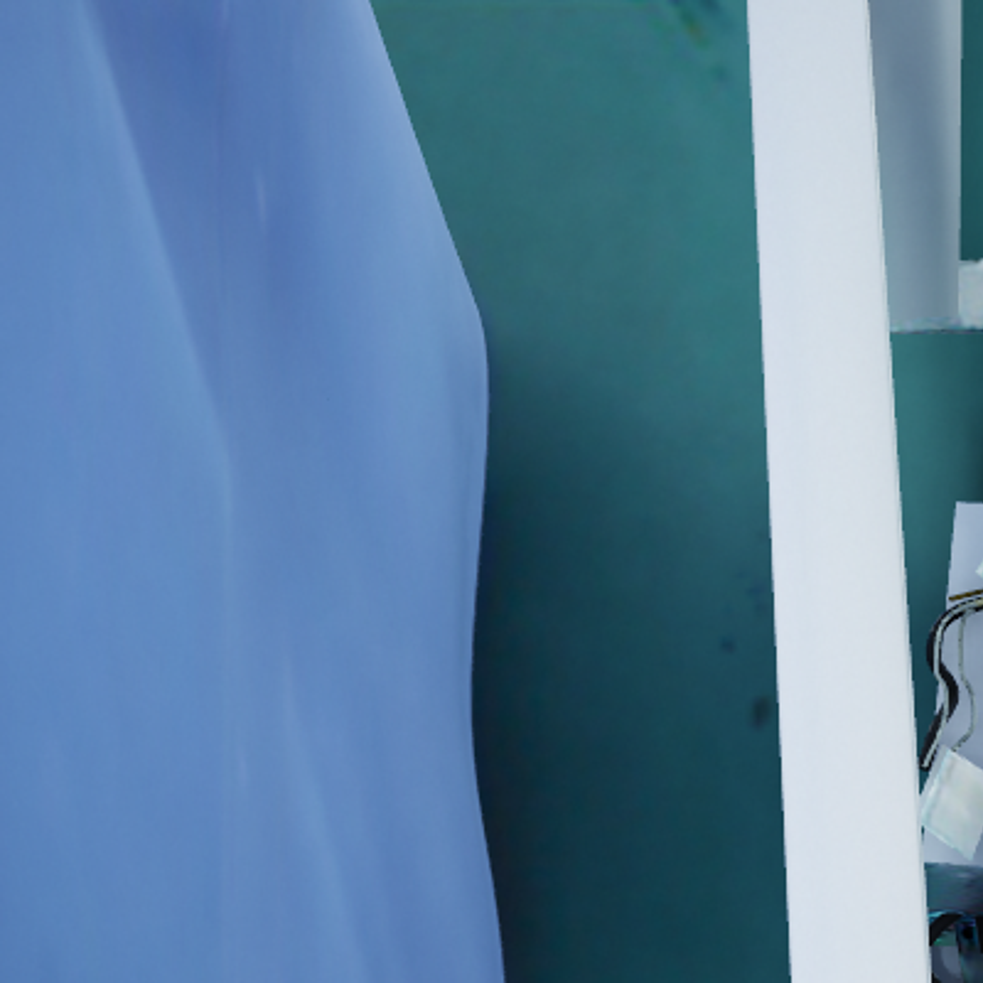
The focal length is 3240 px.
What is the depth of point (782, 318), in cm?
78.7
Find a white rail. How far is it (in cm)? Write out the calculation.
Position in the image: (814, 308)
Edges: (769, 494), (899, 488)
Apparent span = sqrt((899 - 769)^2 + (494 - 488)^2) = 130 px
True span ≈ 3.1 cm
Depth = focal length * true span / apparent span = 3240 * 3.1 / 130 = 77.3 cm
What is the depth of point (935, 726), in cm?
111.3
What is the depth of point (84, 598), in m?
0.680
